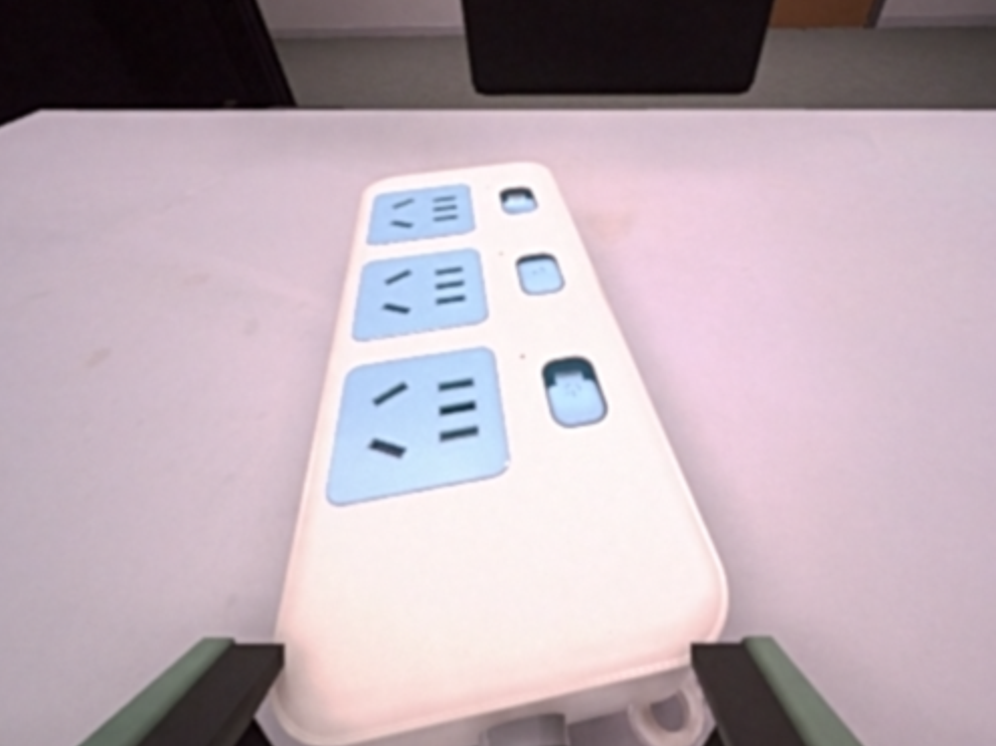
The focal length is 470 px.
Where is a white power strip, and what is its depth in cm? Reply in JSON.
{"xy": [498, 423], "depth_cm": 9.4}
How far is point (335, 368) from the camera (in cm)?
10.8
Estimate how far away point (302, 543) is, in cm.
7.9
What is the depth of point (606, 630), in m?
0.068
